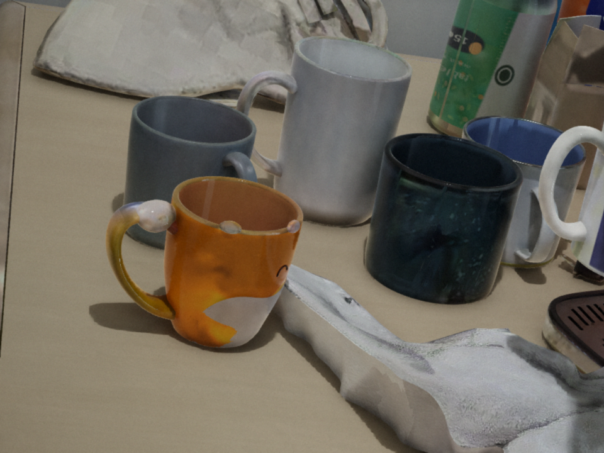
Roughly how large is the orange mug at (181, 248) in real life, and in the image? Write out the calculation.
True span ≈ 11.9 cm
Edge pixels: (107, 225), (285, 281)
Span in the image = √((285 - 107)² + (281 - 225)²) = 187 px
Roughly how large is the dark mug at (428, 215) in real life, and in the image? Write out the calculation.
True span ≈ 9.9 cm
Edge pixels: (374, 202), (507, 236)
Span in the image = √((507 - 374)² + (236 - 202)²) = 137 px
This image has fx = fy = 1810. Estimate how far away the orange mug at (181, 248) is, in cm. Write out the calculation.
Distance = focal length · true span / span in the image = 1810 · 11.9 / 187 = 115.2 cm
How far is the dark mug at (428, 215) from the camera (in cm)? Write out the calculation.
Distance = focal length · true span / span in the image = 1810 · 9.9 / 137 = 130.8 cm
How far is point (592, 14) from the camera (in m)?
1.585
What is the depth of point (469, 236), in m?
1.284
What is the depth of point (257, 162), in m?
1.381
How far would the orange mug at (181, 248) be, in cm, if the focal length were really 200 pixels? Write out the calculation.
Distance = focal length · true span / span in the image = 200 · 11.9 / 187 = 12.7 cm
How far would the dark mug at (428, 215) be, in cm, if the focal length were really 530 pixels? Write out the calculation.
Distance = focal length · true span / span in the image = 530 · 9.9 / 137 = 38.3 cm
